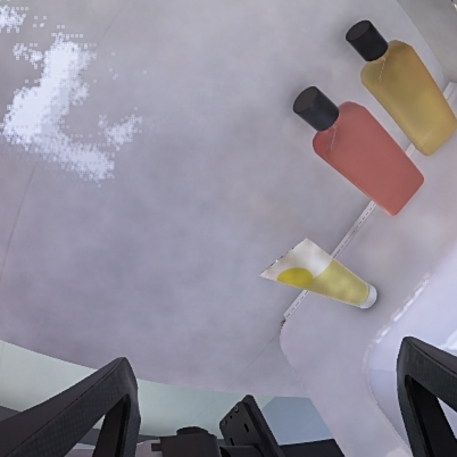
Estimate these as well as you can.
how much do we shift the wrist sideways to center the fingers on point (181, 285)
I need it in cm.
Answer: 8.6 cm to the left, roughly.
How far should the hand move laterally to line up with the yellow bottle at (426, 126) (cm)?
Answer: Maybe 21.3 cm to the right.
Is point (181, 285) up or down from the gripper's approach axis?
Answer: To aim directly at point (181, 285), the end effector must shift, in its own frame, down.
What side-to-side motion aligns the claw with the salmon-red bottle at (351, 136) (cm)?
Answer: About 9.9 cm to the right, I think.
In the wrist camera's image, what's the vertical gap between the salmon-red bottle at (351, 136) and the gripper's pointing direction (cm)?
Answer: Should be 5.4 cm up.
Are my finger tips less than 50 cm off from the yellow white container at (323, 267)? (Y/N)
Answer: Y
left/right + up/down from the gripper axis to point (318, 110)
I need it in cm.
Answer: 6.1 cm to the right and 7.8 cm up to line up with point (318, 110).
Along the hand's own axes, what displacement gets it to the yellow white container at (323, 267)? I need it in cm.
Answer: In the end effector's own frame, reaching the yellow white container at (323, 267) takes a move of 6.9 cm to the right, 6.8 cm down and 20.0 cm forward.
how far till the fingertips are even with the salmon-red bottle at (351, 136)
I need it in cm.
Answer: Still 23.8 cm.
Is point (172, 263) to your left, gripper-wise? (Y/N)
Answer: Y
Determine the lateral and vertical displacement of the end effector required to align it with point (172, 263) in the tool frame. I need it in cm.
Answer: The sideways and vertical offset from the gripper's axis to point (172, 263) is 9.2 cm to the left and 8.9 cm down.
